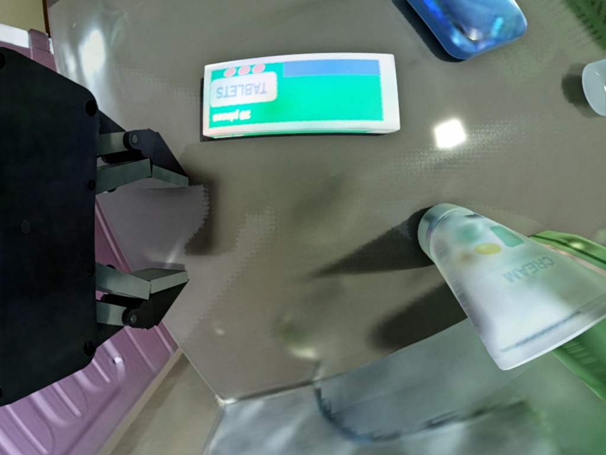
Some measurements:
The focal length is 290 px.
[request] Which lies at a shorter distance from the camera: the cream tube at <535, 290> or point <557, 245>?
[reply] cream tube at <535, 290>
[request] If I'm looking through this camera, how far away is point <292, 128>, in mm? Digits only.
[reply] 138
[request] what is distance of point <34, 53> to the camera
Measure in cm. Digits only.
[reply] 18.5
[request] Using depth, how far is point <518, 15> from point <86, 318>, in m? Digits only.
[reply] 0.243
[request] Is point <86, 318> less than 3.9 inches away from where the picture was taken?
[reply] yes
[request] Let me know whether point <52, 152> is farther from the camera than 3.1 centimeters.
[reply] yes
